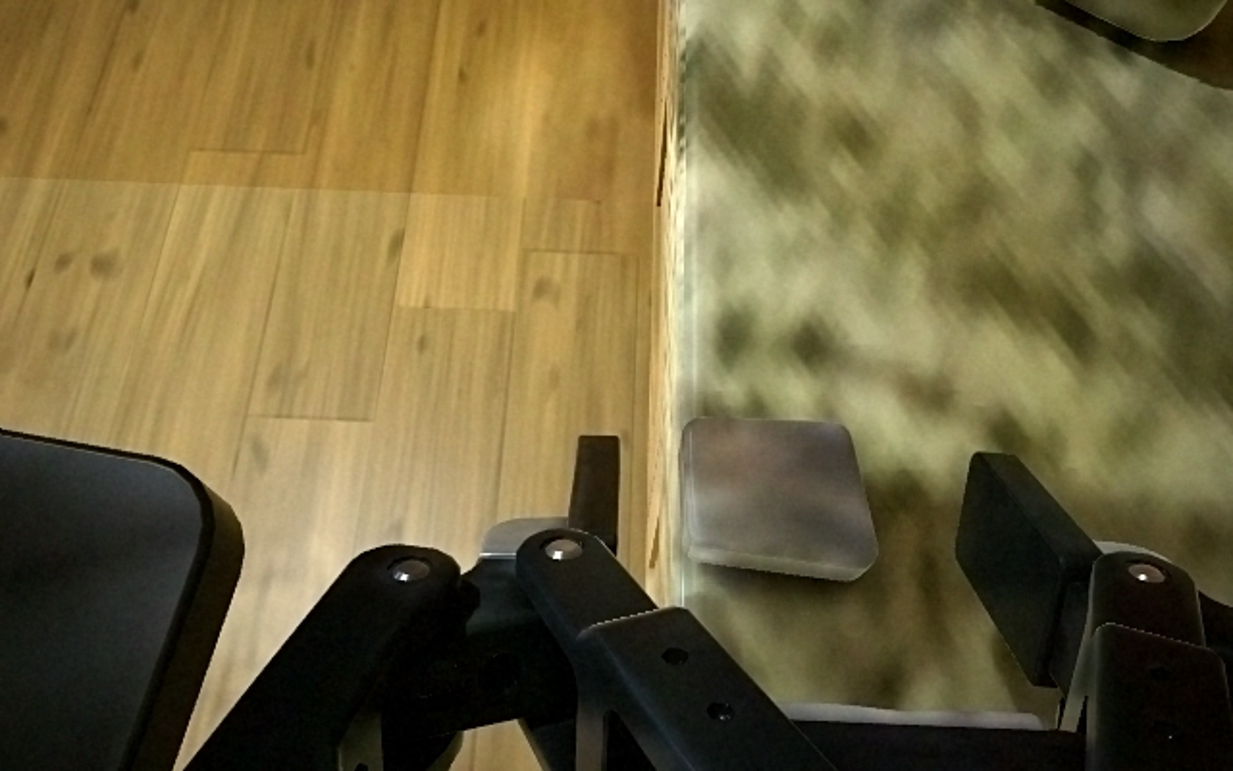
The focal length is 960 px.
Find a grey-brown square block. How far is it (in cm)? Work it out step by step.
Pixel: (740, 498)
Opposite edges: (680, 495), (866, 501)
Size in the image = √((866 - 680)² + (501 - 495)²) = 186 px
Real size ≈ 3.6 cm
Distance from the camera = focal length · real size / size in the image = 960 · 3.6 / 186 = 18.6 cm
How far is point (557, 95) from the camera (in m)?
1.33
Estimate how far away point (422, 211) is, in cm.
125.0
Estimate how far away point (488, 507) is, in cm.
108.2
